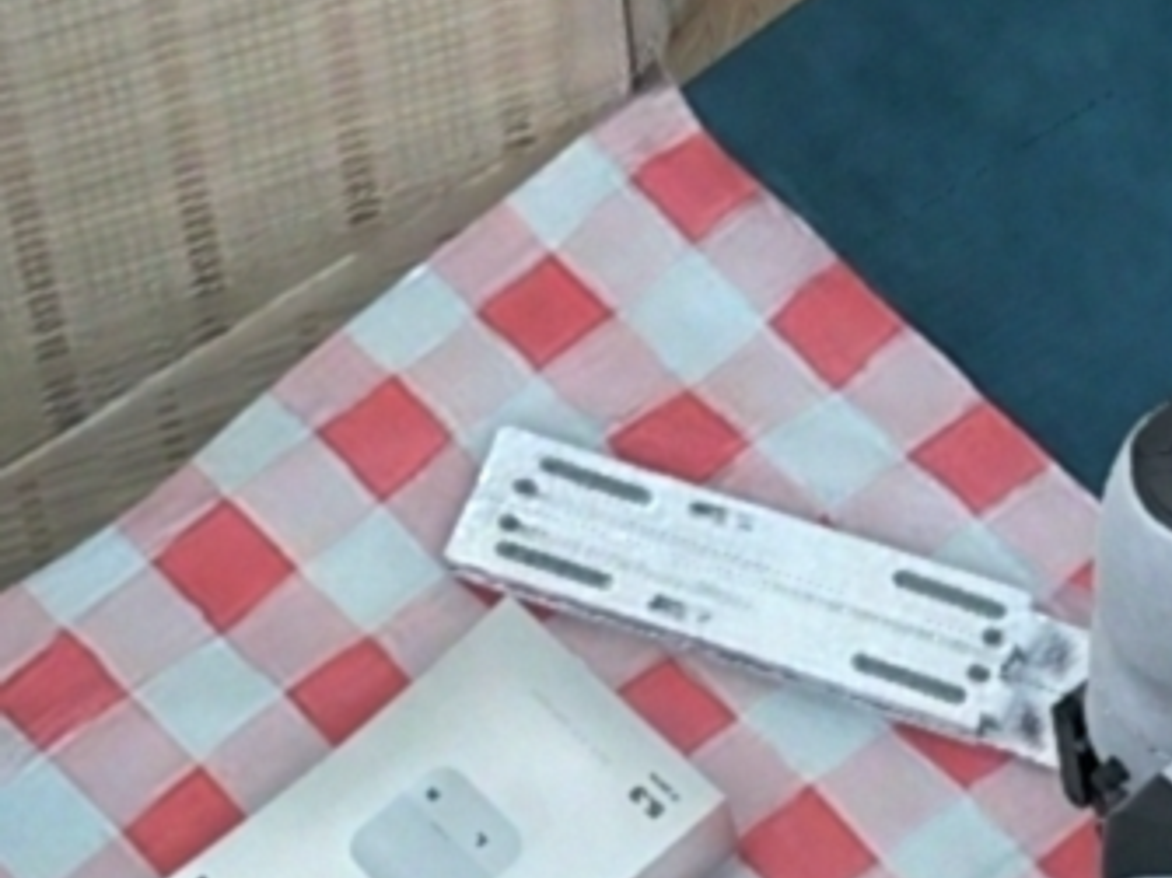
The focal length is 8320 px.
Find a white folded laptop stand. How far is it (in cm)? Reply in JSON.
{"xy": [771, 571], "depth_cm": 317.6}
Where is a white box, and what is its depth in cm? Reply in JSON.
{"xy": [453, 841], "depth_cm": 307.8}
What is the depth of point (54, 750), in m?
3.14
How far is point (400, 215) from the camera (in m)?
3.32
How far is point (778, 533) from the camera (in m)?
3.19
